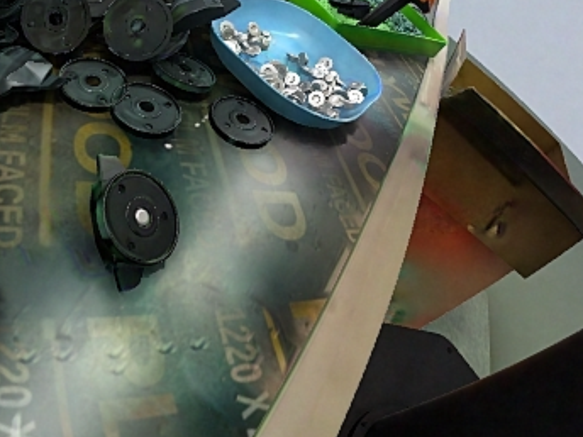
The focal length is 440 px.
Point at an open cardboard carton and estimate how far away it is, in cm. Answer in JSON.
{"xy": [519, 212], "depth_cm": 79.7}
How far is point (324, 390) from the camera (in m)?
0.186
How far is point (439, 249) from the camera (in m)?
0.981
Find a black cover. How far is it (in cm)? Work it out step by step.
Pixel: (229, 104)
Edges: (210, 107), (270, 137)
Apparent size = sqrt((270 - 210)^2 + (137 - 107)^2) = 67 px
Real size: about 4.3 cm
Distance = focal length * real size / apparent size = 440 * 4.3 / 67 = 28.2 cm
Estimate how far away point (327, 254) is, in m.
0.245
